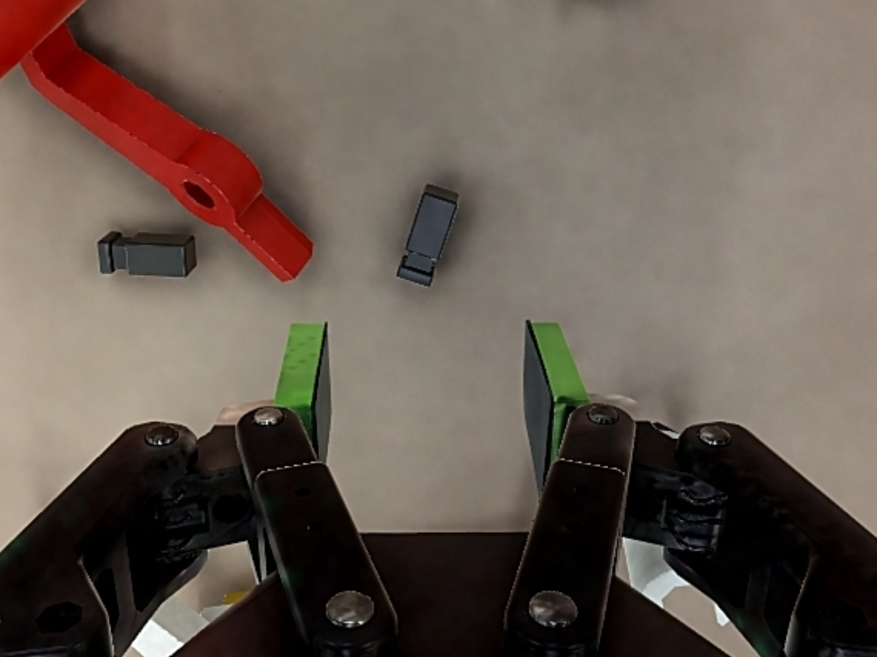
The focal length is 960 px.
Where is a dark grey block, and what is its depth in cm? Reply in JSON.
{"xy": [436, 228], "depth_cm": 27.8}
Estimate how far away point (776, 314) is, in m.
0.288
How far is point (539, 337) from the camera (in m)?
0.205
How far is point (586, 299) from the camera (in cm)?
29.3
